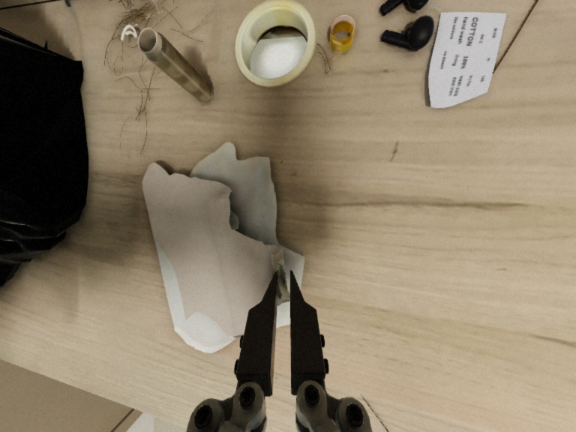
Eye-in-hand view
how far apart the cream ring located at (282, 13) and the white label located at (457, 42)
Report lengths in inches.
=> Approx. 5.7 in.
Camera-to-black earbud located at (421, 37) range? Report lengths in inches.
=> Approx. 5.2 in.
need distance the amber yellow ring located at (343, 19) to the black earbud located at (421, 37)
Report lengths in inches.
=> Approx. 2.3 in.
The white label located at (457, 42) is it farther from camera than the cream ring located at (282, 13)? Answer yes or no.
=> No.
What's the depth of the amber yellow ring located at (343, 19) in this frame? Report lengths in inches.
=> Approx. 5.7 in.
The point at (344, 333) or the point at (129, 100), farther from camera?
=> The point at (129, 100).
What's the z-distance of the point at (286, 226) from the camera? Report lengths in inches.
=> Approx. 6.8 in.
